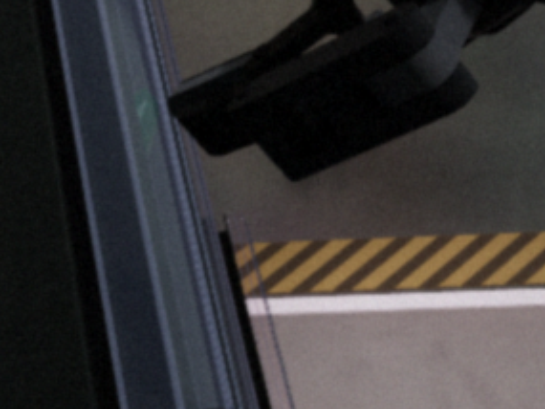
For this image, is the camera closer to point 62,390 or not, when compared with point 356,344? yes
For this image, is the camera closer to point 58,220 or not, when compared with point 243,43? yes
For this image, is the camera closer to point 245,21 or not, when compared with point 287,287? no
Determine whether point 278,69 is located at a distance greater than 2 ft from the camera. no
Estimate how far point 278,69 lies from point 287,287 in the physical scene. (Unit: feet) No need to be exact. 5 ft
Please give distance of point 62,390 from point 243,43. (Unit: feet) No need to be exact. 5 ft
